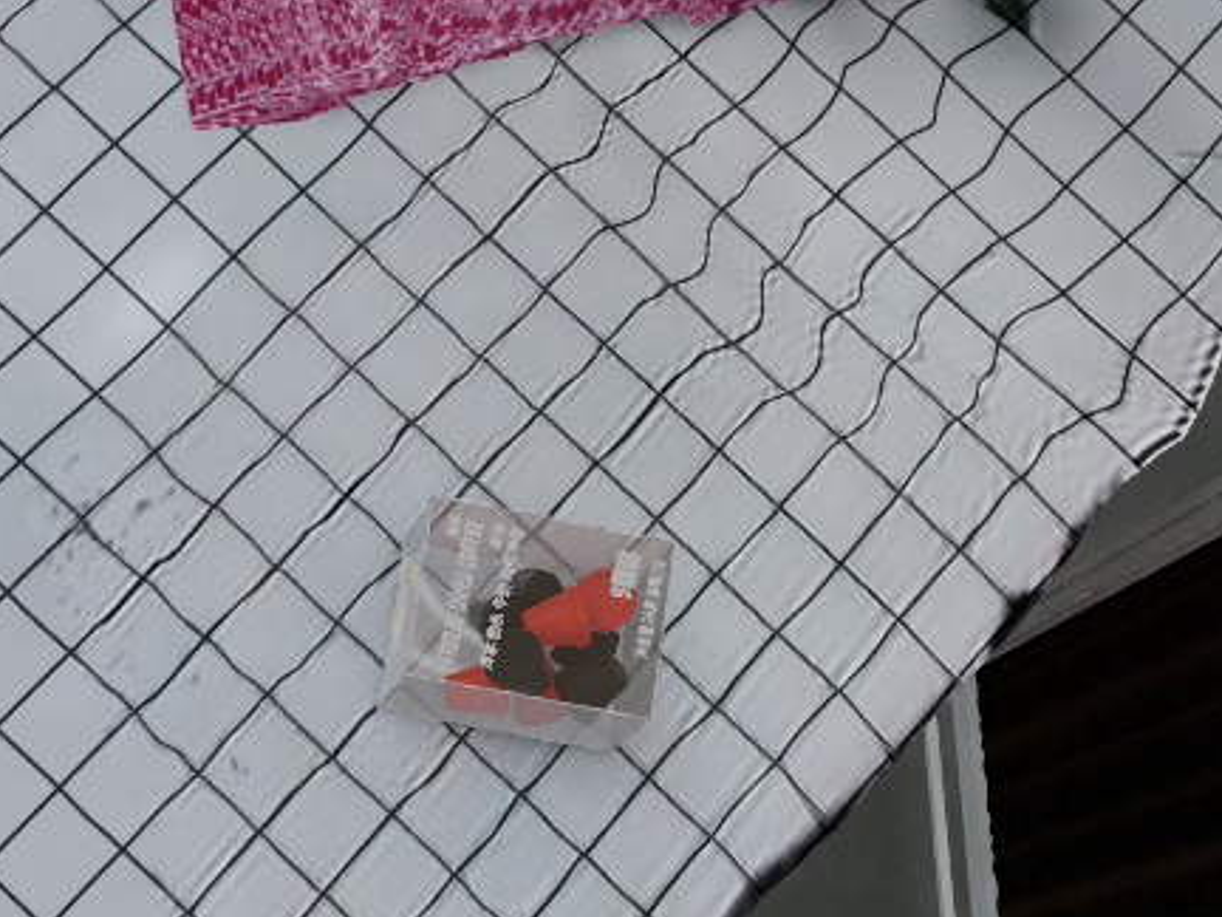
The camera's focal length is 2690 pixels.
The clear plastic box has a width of 0.12 m.
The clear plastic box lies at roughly 1.17 m from the camera.
